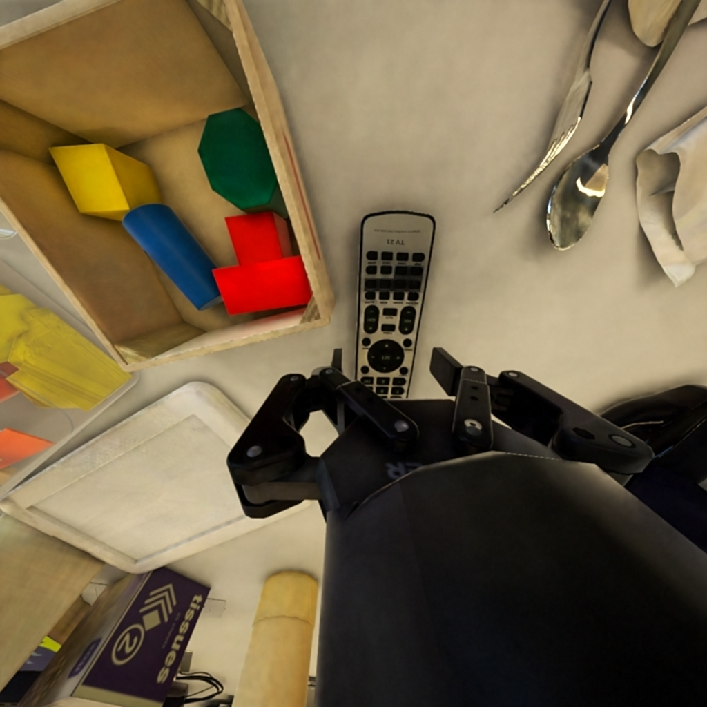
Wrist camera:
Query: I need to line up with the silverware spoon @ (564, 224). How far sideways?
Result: right: 123 mm
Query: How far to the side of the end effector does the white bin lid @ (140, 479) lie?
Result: left: 274 mm
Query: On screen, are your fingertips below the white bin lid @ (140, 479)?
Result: no
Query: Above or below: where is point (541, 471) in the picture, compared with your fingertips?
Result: below
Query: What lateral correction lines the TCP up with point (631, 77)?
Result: right: 141 mm
